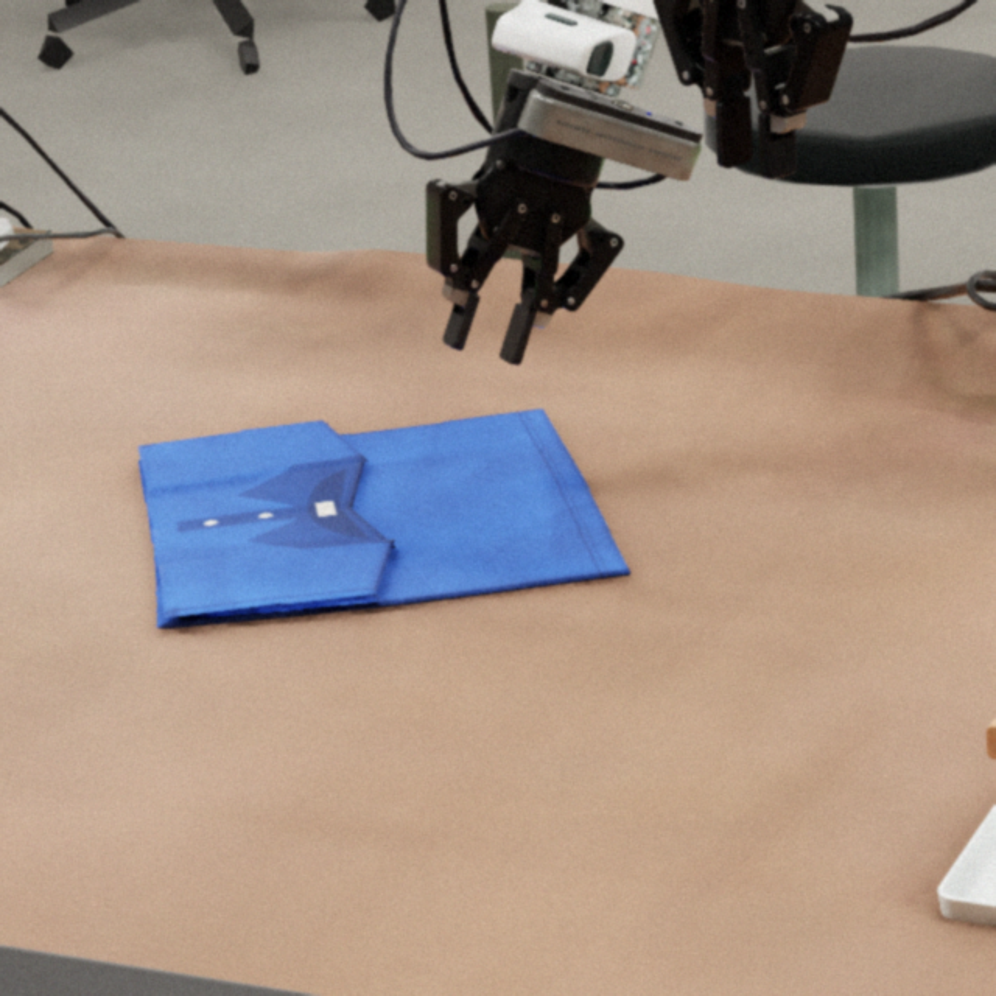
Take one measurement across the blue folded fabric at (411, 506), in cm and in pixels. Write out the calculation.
Physical size ≈ 28.9 cm
Edge pixels: (150, 535), (589, 488)
Size in pixels = √((589 − 150)² + (535 − 488)²) = 442 px
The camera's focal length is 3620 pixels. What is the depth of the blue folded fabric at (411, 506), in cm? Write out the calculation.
Distance = focal length × physical size / size in pixels = 3620 × 28.9 / 442 = 236.7 cm
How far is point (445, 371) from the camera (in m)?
2.62
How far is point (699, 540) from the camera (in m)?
2.30
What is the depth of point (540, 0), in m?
2.29
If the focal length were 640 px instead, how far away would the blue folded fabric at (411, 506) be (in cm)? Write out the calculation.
Distance = focal length × physical size / size in pixels = 640 × 28.9 / 442 = 41.8 cm
